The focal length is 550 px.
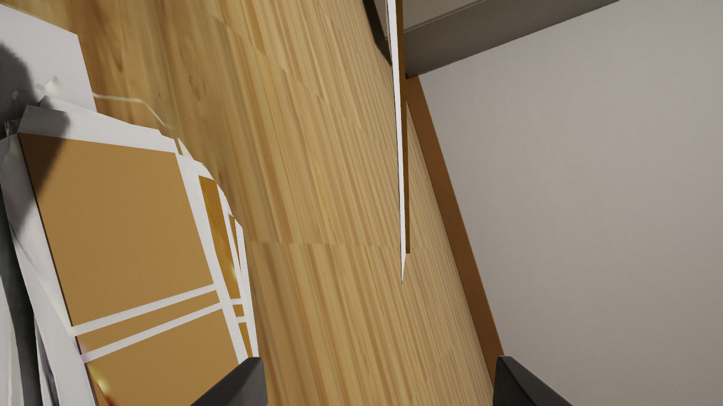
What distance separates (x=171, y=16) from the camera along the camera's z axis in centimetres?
57.3

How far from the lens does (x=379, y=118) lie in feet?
5.206

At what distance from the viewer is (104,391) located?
1.041ft

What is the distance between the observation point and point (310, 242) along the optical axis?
756 mm

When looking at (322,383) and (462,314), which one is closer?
(322,383)

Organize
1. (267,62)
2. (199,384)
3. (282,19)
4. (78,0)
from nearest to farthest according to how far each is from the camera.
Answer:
1. (199,384)
2. (78,0)
3. (267,62)
4. (282,19)

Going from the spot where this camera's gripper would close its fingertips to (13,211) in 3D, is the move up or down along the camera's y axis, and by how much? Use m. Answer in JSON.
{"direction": "up", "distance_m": 0.032}

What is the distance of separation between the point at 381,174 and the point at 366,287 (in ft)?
1.564

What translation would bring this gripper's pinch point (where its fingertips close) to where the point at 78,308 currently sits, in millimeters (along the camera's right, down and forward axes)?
(-168, 25, 205)

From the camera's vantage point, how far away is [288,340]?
60.0 centimetres

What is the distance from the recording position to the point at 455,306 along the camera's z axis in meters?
1.882

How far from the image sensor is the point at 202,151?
1.794 feet

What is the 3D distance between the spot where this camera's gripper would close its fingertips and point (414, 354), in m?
1.051

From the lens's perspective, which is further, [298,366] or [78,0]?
[298,366]

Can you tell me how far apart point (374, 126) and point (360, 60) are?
0.789 ft

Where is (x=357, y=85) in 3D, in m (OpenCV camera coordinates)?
(-0.010, -0.307, 1.429)

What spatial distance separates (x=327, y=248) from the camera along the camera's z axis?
81.4 cm

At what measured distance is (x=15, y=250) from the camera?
11.58 inches

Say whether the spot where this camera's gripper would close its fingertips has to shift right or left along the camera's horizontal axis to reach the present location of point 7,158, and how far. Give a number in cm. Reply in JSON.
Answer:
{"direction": "left", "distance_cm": 20.1}

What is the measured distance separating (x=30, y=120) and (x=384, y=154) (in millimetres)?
1188

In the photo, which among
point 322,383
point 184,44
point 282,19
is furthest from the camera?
point 282,19

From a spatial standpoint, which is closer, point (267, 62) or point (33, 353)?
point (33, 353)

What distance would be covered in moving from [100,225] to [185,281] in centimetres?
8.9

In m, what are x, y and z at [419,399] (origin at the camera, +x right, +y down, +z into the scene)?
(0.112, 0.378, 1.052)

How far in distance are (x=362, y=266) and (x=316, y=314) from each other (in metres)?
0.273

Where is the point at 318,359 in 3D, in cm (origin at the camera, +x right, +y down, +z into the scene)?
(-5.2, 18.8, 65.9)

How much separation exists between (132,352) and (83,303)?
0.047 m
